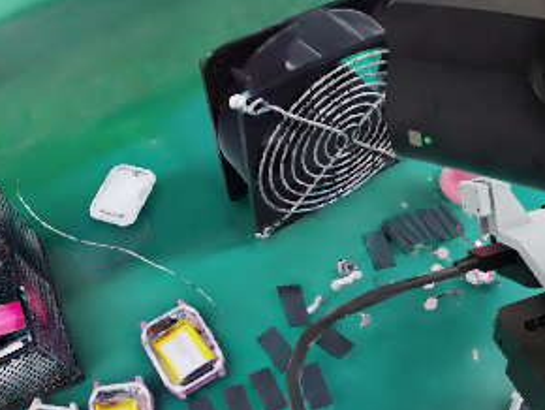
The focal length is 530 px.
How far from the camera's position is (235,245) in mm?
321

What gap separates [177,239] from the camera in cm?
32.5

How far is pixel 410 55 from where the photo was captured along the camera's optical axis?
151mm

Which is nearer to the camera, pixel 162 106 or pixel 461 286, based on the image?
pixel 461 286

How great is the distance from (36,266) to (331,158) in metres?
0.184

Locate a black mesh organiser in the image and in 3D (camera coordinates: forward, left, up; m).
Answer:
(14, 373), at (0.234, 0.132, -0.080)

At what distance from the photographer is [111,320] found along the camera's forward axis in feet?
0.976

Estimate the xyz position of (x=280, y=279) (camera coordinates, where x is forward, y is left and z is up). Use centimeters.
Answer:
(30.8, -0.5, -4.4)

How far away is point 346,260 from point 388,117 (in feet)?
0.532

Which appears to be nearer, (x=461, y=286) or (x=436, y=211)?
(x=461, y=286)

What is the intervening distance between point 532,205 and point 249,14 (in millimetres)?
284

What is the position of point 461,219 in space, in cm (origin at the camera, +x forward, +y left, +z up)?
(32.6, -12.2, -0.7)

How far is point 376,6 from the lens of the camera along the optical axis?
0.899 ft

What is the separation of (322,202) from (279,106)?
0.349 feet

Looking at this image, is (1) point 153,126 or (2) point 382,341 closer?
(2) point 382,341

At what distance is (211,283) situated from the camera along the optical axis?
308 mm

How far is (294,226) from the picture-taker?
327 millimetres

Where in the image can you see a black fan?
(318, 134)

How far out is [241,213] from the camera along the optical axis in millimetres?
334
